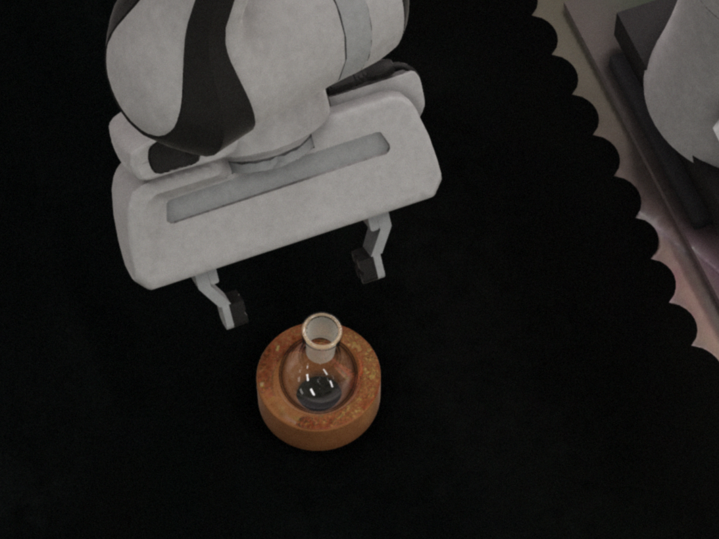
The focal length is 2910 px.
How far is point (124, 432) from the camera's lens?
1852 mm

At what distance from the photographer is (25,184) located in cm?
194.4

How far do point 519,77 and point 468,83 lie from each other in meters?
0.035

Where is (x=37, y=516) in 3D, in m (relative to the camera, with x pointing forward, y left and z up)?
(1.823, 0.202, -0.155)

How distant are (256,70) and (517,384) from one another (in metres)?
0.378

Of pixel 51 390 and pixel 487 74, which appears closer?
pixel 51 390

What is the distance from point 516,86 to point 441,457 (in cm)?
28.7

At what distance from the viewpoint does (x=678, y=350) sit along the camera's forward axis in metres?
1.881

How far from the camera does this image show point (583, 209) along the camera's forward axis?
1.933m

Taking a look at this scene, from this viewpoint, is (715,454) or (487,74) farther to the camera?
(487,74)

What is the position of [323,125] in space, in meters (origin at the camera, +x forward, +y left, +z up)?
(1.753, 0.022, 0.087)

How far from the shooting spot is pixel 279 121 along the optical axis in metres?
1.715

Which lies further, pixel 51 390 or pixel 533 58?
pixel 533 58

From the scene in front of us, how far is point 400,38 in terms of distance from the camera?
1650 millimetres

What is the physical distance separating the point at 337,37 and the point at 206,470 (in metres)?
0.355

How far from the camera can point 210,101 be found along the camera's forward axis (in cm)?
156.5

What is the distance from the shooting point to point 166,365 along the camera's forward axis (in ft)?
6.154

